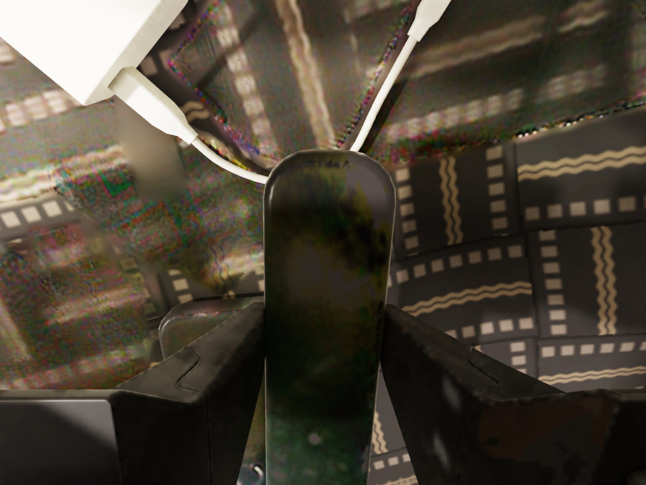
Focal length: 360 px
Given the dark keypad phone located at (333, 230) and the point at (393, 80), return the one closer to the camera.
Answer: the dark keypad phone located at (333, 230)
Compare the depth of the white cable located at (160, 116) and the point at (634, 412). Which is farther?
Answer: the white cable located at (160, 116)
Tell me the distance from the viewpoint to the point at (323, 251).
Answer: 9.0 cm
